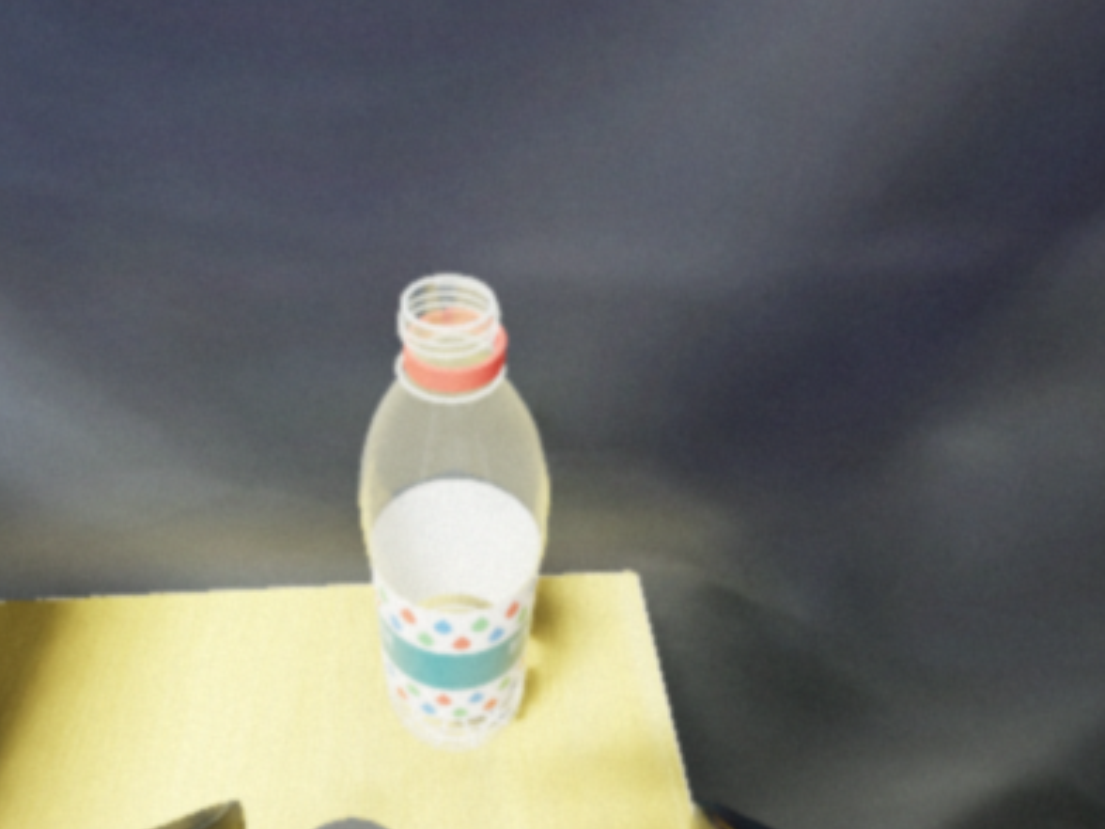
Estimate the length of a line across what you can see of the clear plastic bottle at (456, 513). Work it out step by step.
Real size ≈ 6.0 cm
Opposite edges: (360, 513), (546, 513)
Size in the image = 546 − 360 = 186 px
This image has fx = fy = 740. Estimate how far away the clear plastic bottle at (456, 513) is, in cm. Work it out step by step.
Distance = focal length × real size / size in the image = 740 × 6.0 / 186 = 23.9 cm
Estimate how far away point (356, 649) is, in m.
0.376
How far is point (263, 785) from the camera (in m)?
0.329
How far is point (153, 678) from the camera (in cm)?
36.4
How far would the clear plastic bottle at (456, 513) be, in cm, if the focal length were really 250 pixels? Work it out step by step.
Distance = focal length × real size / size in the image = 250 × 6.0 / 186 = 8.1 cm
